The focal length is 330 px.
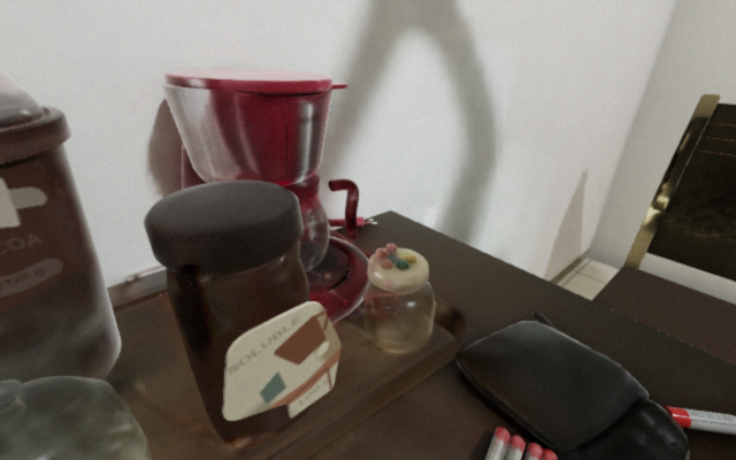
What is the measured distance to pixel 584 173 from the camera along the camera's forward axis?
1463 millimetres

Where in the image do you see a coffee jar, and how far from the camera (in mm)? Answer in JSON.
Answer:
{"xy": [243, 347], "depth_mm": 196}

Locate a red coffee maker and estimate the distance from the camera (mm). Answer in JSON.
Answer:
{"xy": [243, 122], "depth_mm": 293}

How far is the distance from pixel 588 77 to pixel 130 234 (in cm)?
135.8

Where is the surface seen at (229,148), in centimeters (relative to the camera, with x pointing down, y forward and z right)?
(-7.4, 30.7, -12.7)

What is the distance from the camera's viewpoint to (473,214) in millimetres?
943

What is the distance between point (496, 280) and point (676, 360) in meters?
0.188

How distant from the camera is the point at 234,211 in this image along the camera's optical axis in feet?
0.610

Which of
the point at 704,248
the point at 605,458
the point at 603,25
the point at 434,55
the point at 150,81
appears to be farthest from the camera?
the point at 603,25

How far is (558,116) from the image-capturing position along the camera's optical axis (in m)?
1.081

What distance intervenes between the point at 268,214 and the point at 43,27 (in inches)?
12.53

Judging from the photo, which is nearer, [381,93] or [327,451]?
[327,451]

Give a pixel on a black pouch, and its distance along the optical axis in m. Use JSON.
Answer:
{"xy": [610, 409], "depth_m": 0.257}

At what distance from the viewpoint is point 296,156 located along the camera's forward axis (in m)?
0.332

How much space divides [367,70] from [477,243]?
661 mm

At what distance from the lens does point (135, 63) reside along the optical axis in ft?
1.155

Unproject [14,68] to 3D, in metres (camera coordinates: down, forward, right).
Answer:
(-0.145, 0.299, -0.317)

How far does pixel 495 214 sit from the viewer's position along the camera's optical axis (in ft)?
3.390

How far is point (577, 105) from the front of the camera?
115.1 cm

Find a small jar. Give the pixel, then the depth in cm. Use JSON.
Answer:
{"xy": [413, 313], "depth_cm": 30.7}

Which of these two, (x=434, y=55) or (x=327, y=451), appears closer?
(x=327, y=451)
